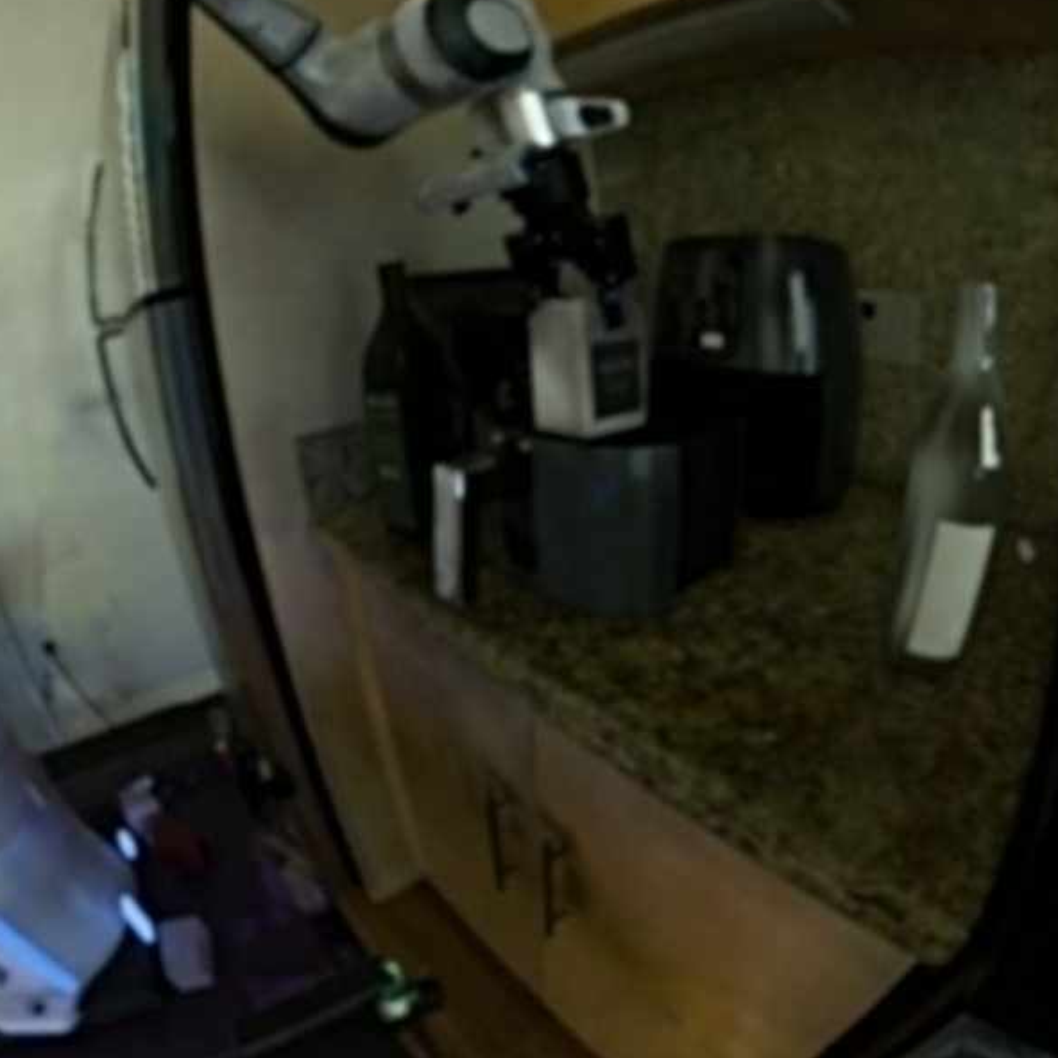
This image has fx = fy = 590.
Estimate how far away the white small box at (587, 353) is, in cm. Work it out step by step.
True size ~ 12.3 cm
Opposite edges: (585, 299), (592, 436)
Size in the image = sqrt((592 - 585)**2 + (436 - 299)**2) = 137 px
Depth = focal length * true size / size in the image = 590 * 12.3 / 137 = 53.0 cm
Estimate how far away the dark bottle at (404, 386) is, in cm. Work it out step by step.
True size ~ 27.9 cm
Opposite edges: (393, 284), (421, 542)
Size in the image = sqrt((421 - 393)**2 + (542 - 284)**2) = 260 px
Depth = focal length * true size / size in the image = 590 * 27.9 / 260 = 63.3 cm
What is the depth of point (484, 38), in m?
0.31
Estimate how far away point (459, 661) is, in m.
0.58
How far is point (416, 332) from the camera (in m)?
0.59
